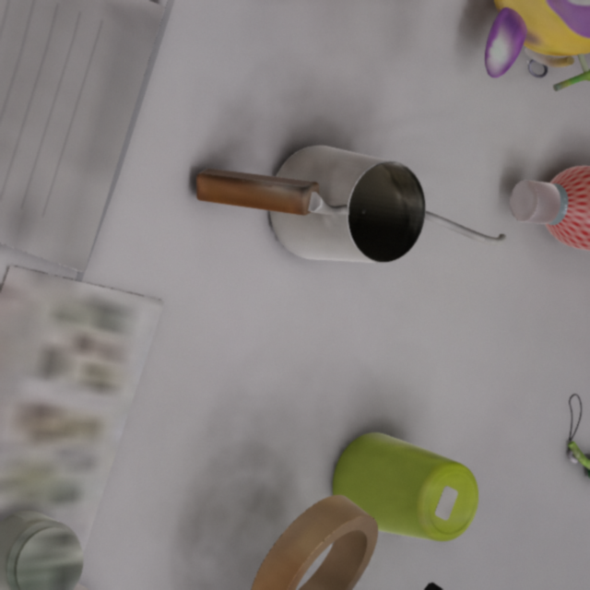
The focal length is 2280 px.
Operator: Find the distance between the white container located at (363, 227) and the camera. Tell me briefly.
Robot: The camera is 1.57m from the white container located at (363, 227).
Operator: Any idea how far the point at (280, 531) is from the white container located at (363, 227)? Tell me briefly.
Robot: About 0.22m apart.
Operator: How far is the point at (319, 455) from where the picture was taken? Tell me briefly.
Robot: I'd estimate 1.60m.
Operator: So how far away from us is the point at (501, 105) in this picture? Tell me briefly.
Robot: The point at (501, 105) sits about 1.67m away.
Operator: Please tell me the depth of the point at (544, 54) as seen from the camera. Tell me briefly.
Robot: Roughly 1.67m.
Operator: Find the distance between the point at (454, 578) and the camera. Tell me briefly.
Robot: It's about 1.69m away.
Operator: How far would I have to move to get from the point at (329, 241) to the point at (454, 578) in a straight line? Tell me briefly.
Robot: Roughly 0.32m.
